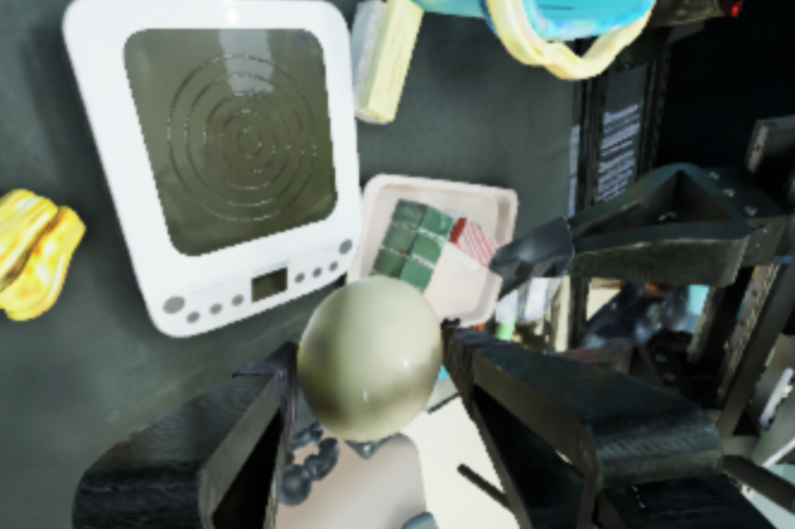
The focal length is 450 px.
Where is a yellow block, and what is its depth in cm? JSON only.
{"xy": [401, 13], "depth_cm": 29.7}
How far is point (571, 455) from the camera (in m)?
0.075
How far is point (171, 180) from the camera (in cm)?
23.6
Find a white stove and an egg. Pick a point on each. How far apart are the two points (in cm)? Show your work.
White stove: pixel (235, 202), depth ≈ 26.2 cm
Egg: pixel (353, 374), depth ≈ 11.5 cm
Gap across the image ≈ 10.0 cm
Depth gap = 26.2 - 11.5 = 14.7 cm
Straight-line distance = √(gap across the image² + depth gap²) = √(10.0² + 14.7²) = 17.8 cm
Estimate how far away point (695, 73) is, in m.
0.630
